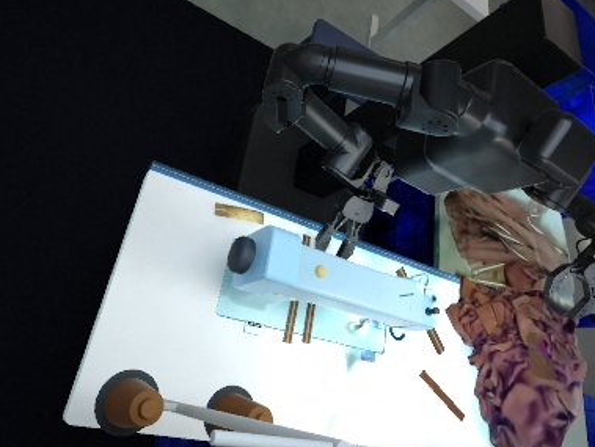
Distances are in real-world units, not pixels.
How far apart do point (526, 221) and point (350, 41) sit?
104.6cm

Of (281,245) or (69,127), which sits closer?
(281,245)

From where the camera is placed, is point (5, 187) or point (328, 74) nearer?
point (328, 74)

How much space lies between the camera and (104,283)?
1592 millimetres

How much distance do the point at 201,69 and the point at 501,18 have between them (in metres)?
1.362

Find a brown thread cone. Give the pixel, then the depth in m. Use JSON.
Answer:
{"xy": [124, 413], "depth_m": 0.589}

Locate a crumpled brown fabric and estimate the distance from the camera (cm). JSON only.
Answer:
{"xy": [539, 403], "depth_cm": 130.9}

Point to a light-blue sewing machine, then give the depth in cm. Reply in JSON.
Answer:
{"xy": [262, 298], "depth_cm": 97.9}

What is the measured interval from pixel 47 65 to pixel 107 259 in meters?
0.750

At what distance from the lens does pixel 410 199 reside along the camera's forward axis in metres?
1.726

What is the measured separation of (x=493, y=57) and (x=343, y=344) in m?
0.776

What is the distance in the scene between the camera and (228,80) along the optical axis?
2.049 m

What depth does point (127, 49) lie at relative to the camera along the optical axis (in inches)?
72.05

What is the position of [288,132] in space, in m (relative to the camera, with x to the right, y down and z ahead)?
(-0.033, -0.365, 1.756)

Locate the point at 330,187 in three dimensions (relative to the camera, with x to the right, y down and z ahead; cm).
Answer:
(12.7, -13.9, 166.1)

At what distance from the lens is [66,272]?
1.541 meters

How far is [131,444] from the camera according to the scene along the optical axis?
60.14 inches

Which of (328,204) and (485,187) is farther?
(328,204)

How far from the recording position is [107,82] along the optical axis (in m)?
1.755

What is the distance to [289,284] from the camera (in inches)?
32.07
